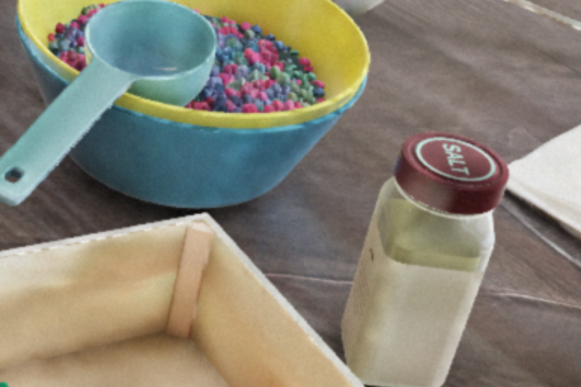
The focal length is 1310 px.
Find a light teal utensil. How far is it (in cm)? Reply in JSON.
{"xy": [119, 60], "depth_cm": 62.4}
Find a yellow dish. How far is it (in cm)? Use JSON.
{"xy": [331, 35], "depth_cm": 68.2}
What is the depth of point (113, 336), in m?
0.55
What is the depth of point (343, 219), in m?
0.67
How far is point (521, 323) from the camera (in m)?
0.62
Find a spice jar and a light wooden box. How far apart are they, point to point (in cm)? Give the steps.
Spice jar: pixel (381, 338), depth: about 54.4 cm
Light wooden box: pixel (205, 336), depth: about 55.0 cm
Gap in the image plane: about 7.3 cm
Depth gap = 55.0 - 54.4 = 0.6 cm
Distance = sqrt(gap in the image plane^2 + depth gap^2) = sqrt(7.3^2 + 0.6^2) = 7.3 cm
